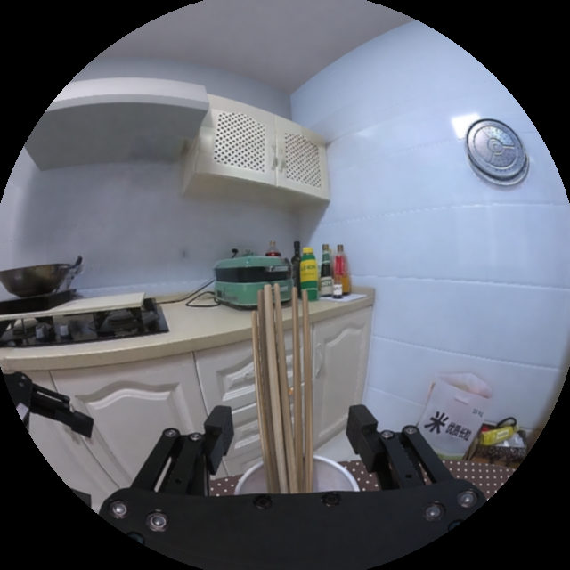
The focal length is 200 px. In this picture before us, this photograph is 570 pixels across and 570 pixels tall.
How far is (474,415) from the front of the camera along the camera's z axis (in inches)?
15.52

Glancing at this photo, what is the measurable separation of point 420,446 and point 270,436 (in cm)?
10.8

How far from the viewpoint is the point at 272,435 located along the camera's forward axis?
0.389 feet

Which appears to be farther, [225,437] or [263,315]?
[263,315]

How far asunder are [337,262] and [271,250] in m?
0.36

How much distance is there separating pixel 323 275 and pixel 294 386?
881mm

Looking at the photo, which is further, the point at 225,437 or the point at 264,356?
the point at 264,356

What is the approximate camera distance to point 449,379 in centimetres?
59.0

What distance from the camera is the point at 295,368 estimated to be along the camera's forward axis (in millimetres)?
142

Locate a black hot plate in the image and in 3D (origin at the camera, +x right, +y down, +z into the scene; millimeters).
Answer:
(54, 297), at (-753, 42, 356)

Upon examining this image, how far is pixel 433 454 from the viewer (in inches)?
1.45

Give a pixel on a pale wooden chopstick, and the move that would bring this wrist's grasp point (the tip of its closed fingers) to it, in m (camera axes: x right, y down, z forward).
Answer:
(268,321), offset (-0.015, -0.039, 0.072)

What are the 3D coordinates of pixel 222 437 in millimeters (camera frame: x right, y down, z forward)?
(-26, 63, 65)

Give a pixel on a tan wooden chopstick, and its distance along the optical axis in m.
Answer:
(299, 449), 0.115 m

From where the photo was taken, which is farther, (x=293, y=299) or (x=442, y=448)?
(x=442, y=448)

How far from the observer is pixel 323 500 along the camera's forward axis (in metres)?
0.03

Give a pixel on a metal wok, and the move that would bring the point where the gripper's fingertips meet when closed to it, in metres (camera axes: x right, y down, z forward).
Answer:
[59,271], offset (-0.740, -0.111, 0.290)

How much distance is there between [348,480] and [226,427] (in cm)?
10.4

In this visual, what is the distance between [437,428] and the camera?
0.50m

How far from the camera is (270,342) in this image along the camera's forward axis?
144mm

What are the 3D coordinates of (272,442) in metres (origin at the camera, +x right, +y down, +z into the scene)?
(-0.009, 0.113, 0.116)
